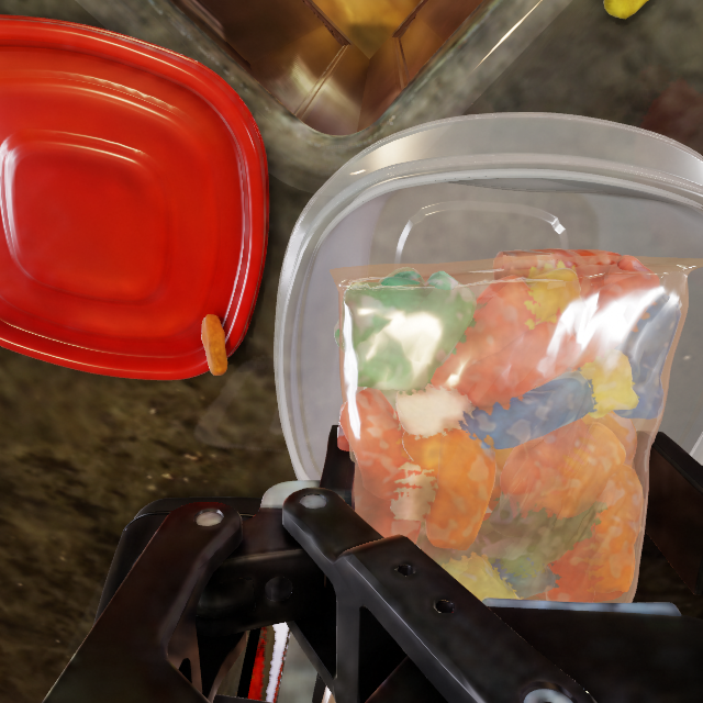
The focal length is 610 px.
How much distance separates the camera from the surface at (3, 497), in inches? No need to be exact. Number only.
15
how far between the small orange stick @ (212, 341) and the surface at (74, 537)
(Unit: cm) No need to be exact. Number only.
20
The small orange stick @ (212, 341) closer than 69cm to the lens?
Yes.
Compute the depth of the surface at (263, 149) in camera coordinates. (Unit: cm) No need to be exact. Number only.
26
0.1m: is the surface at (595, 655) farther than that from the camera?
No.
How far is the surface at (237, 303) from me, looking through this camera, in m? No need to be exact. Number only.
0.29
